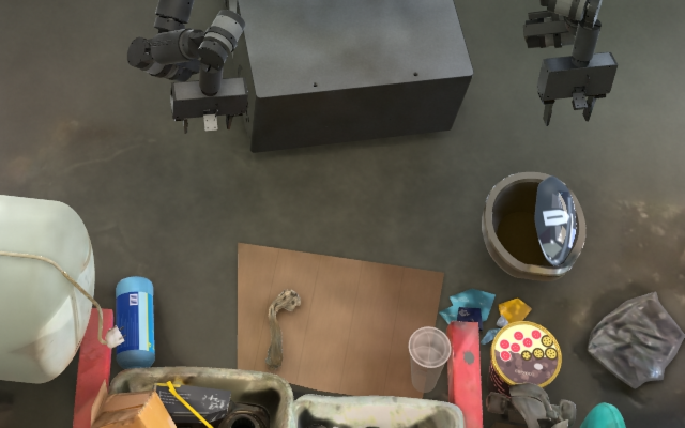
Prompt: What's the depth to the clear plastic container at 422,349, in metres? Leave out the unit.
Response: 2.7

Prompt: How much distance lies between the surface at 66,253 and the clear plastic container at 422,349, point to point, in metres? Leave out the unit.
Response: 0.8

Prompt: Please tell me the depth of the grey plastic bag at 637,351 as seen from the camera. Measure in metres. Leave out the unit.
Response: 2.9

